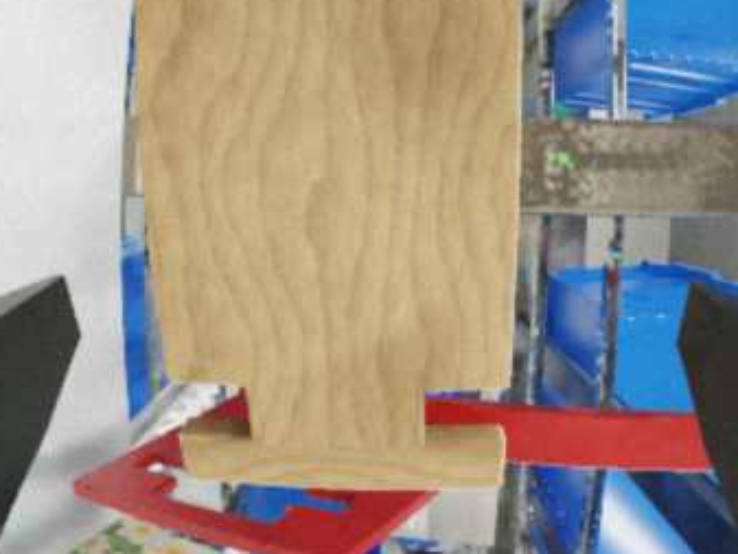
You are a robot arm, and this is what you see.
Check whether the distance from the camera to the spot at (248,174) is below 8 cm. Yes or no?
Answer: No.
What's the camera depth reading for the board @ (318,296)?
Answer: 12.0 cm.
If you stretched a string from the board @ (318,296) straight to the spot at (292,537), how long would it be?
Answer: 8.9 cm.
